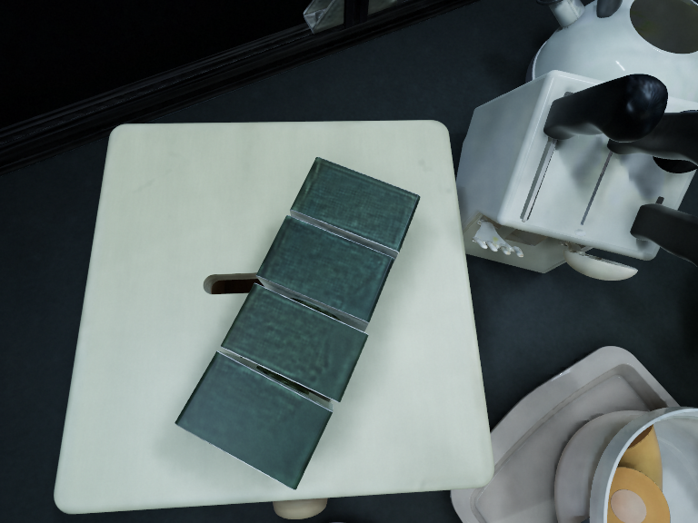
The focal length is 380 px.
> distance camera the toy spoon at column 611, row 271
Give it in inches.
6.5in.
> distance camera pixel column 17, row 359
Give it in inches.
9.5in.
> distance camera the toy knife at column 665, row 234
Give it in inches.
5.5in.
> distance camera the toy fork at column 484, row 233
Give it in inches.
7.7in.
> distance camera pixel column 566, row 177
Give it in inches.
6.3in.
> distance camera the dark green block at column 311, row 344
Give it in inches.
4.1in.
> Can you tell how far pixel column 247, row 249 is from the camera? Give it in inches.
5.9in.
> Is pixel column 105, row 228 nearer to the camera than pixel column 373, row 93, or the other way round?
Pixel column 105, row 228.
